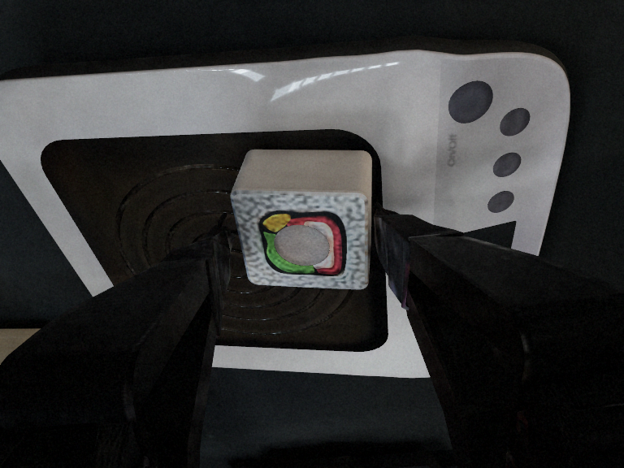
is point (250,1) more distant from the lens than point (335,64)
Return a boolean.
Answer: True
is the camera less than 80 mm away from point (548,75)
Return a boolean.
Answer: False
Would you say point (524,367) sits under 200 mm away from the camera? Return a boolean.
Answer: True
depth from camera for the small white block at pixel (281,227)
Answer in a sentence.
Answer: The small white block at pixel (281,227) lies at roughly 138 mm from the camera.
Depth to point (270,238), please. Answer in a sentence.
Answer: The scene depth at point (270,238) is 141 mm.
